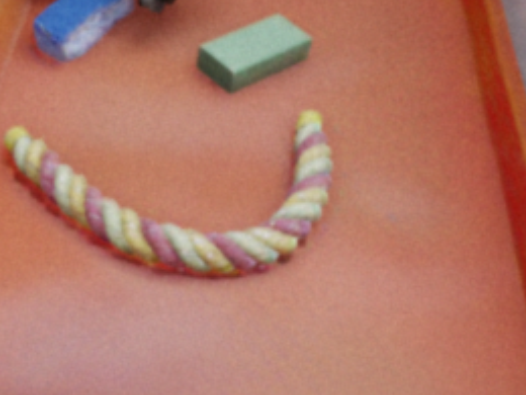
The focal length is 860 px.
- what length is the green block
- 6.3 cm.
